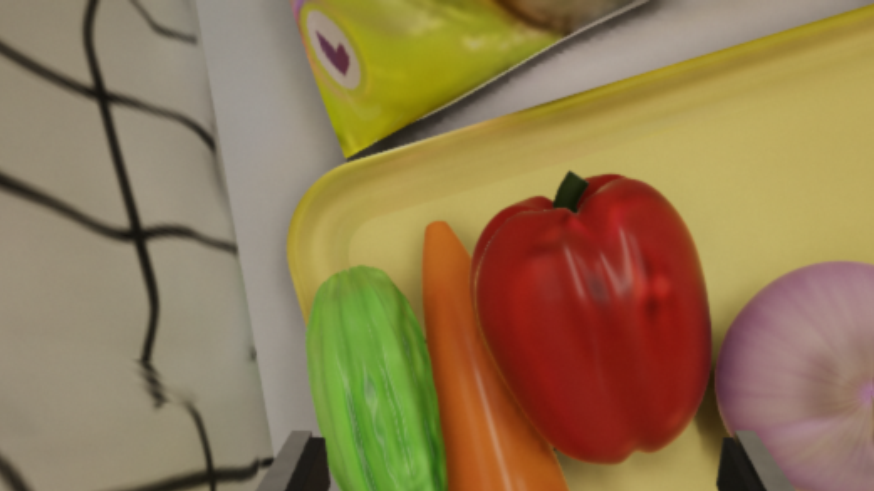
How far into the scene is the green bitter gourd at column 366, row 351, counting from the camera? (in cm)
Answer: 26.2 cm.
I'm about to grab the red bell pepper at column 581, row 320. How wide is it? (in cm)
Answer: 7.5 cm.
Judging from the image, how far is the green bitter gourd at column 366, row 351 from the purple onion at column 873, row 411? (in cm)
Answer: 16.8 cm.
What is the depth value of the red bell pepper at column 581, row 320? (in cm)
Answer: 22.0 cm.
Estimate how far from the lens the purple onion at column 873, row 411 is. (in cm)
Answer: 22.2 cm.
